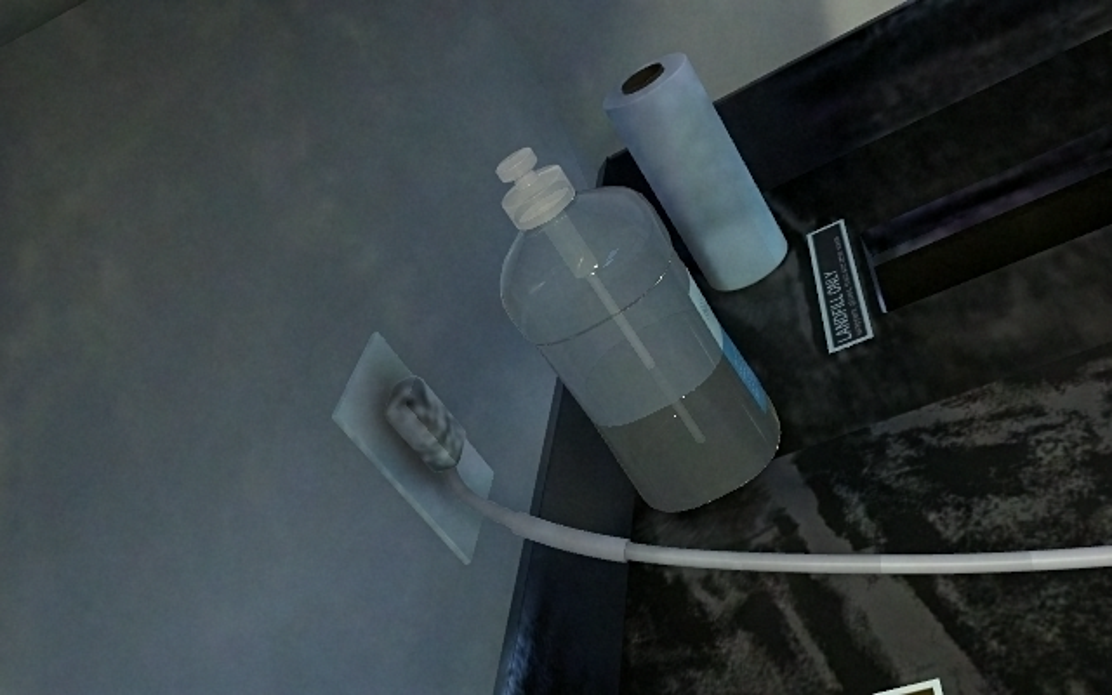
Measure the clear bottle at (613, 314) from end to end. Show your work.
True span ≈ 26.6 cm
Edge pixels: (514, 151), (722, 495)
Span in the image = √((722 − 514)² + (495 − 151)²) = 402 px
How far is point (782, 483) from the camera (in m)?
0.62
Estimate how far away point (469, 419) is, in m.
0.57
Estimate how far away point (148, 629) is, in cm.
32.8
